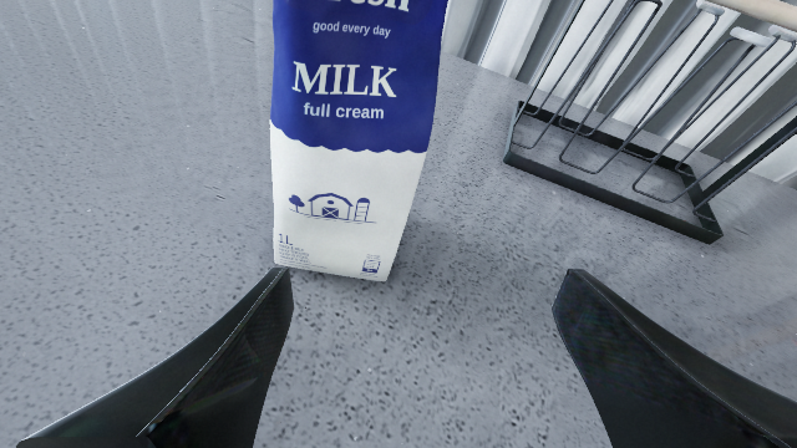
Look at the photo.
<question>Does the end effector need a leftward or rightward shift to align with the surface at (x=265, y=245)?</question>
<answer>left</answer>
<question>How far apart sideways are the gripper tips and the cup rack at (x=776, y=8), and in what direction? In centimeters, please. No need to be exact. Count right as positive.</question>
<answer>27</answer>
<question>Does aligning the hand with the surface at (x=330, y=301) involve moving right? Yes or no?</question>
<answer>No.</answer>
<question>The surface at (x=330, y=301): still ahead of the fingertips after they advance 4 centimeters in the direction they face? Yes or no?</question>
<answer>Yes.</answer>
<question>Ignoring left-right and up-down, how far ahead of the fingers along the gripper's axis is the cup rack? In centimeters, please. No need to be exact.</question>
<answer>20</answer>
